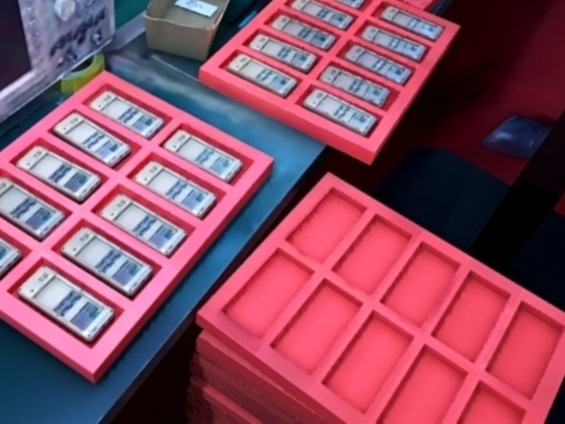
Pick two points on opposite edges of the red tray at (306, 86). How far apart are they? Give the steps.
Real size: about 31.7 cm
Edges: (255, 17), (416, 96)
Size in the image = sqrt((416 - 255)^2 + (96 - 17)^2) = 179 px
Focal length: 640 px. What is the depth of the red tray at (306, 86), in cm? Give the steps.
Depth = focal length * real size / size in the image = 640 * 31.7 / 179 = 113.3 cm
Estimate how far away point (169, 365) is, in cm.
149.2
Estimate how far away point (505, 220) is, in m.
1.23
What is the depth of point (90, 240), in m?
0.81
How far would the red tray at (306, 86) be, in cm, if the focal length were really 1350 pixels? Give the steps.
Depth = focal length * real size / size in the image = 1350 * 31.7 / 179 = 239.1 cm
